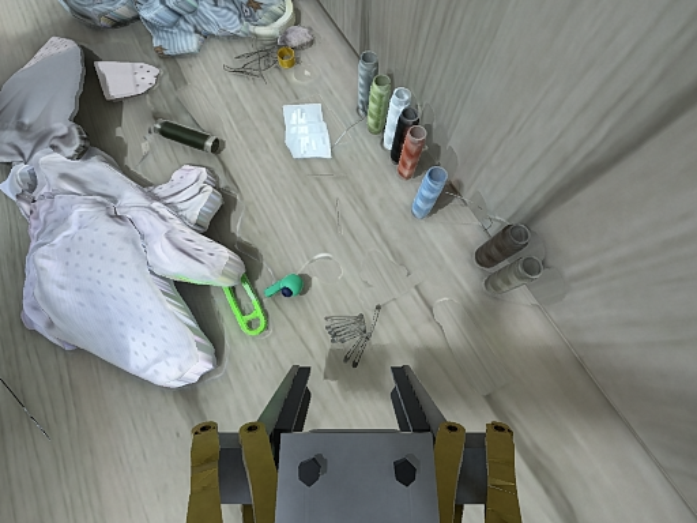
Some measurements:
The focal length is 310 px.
[request] I'd like the distance from the camera to the dark green cylinder located at (x=204, y=140). Use mm.
[reply] 283
[request] I'd like to know which is nearer the camera: the thin spool located at (x=496, y=286) or the white packet located at (x=302, y=119).
[reply] thin spool
[request] Compared with the pale dotted garment located at (x=130, y=263), is the spot at (x=223, y=64) farther from the camera? True or false?
[reply] True.
[request] Between the spot at (x=319, y=492) and the spot at (x=132, y=357), which is nearer the lens?
[reply] spot at (x=319, y=492)
[request] Is it the spot at (x=189, y=213) or the spot at (x=19, y=113) that's farther from the camera?
[reply] spot at (x=19, y=113)
